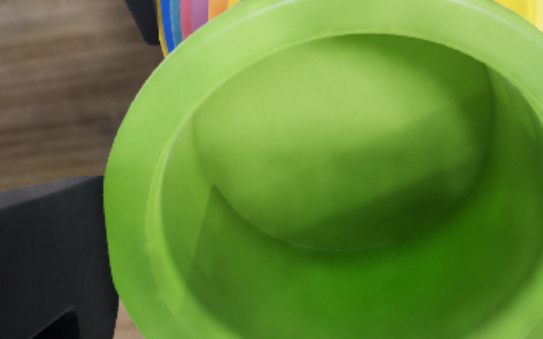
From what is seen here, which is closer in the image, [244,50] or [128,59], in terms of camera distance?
[244,50]

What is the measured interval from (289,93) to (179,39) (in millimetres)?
55

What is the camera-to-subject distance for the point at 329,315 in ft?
0.321

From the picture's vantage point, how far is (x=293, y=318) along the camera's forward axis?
9.6 cm

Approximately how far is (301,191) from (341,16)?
0.042 meters

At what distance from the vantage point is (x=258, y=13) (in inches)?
2.62

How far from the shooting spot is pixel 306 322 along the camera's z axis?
96 mm

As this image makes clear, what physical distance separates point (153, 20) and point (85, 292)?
9.9cm

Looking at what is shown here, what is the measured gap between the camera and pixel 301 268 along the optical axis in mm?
105

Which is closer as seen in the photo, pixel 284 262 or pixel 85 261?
pixel 85 261

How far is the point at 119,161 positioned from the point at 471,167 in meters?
0.050

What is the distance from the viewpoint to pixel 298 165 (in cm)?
10.4

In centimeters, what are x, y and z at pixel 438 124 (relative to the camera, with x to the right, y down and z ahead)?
(2.1, -0.6, 10.1)

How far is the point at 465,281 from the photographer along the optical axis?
0.094 meters

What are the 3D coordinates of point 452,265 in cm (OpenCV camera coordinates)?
(2.2, 1.2, 9.8)

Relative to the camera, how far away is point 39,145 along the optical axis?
0.225 m

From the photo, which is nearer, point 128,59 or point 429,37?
point 429,37

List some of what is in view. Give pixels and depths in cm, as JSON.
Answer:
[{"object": "green toy cup", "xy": [417, 167], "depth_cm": 10.4}]
